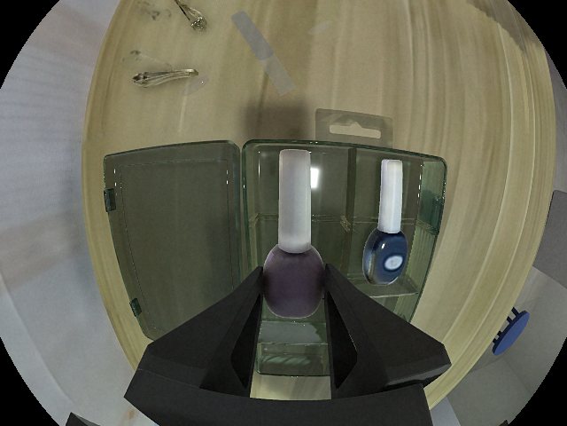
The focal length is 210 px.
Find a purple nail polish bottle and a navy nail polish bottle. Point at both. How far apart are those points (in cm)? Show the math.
Purple nail polish bottle: pixel (287, 275), depth ≈ 10.0 cm
Navy nail polish bottle: pixel (384, 253), depth ≈ 13.0 cm
Gap in the image plane ≈ 6.6 cm
Depth gap = 13.0 - 10.0 = 3.0 cm
Distance = √(gap in the image plane² + depth gap²) = √(6.6² + 3.0²) = 7.2 cm
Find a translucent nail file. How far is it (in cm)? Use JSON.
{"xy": [265, 58], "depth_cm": 12.1}
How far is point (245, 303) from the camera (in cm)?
7.2
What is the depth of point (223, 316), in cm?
6.0
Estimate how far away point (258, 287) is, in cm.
9.4
